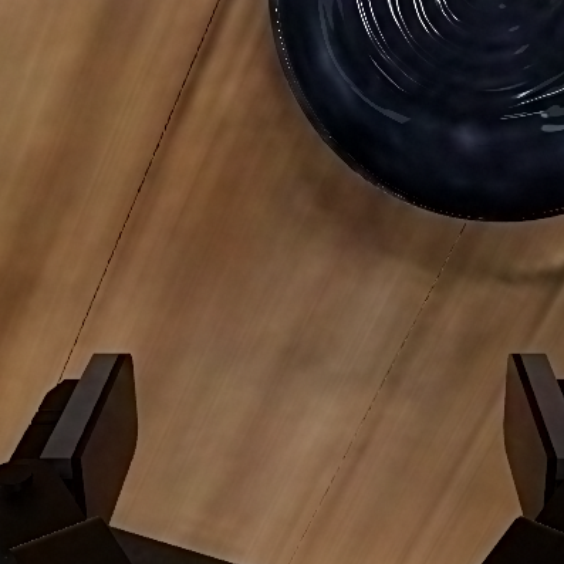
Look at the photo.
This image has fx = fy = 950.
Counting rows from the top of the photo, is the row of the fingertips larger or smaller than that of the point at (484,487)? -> The row number is smaller for the fingertips.
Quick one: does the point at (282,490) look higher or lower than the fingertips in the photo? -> In the photo, the point at (282,490) appears lower than the fingertips.
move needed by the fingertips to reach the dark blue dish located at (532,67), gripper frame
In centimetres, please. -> The fingertips need to go 9.1 cm right, 0.9 cm up and 26.2 cm forward.
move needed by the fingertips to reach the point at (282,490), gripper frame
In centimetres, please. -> The fingertips need to go 2.9 cm left, 21.7 cm down and 25.5 cm forward.
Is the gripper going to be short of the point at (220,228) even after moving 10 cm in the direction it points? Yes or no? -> Yes.
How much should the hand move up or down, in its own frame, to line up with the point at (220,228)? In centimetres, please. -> For the arm to point straight at the point at (220,228), its up/down shift in the gripper frame is 6.7 cm down.
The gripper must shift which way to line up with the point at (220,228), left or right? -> I'm going with left.
